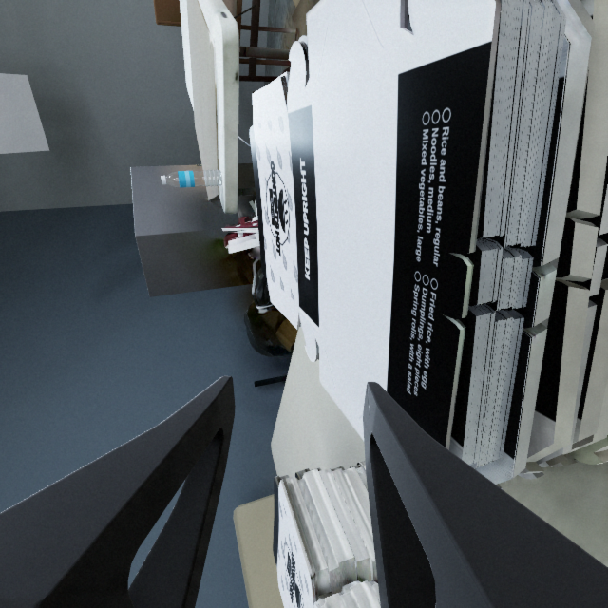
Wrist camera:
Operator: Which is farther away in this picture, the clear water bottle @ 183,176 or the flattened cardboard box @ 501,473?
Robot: The clear water bottle
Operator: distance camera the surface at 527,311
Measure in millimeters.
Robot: Approx. 161 millimeters
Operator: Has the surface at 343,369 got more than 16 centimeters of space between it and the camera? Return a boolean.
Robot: True
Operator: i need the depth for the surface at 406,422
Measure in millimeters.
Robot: Approx. 84 millimeters
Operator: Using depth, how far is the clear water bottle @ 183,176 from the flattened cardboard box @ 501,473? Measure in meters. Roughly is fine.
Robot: Approx. 1.34 meters
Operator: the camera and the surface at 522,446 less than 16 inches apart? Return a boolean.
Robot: True
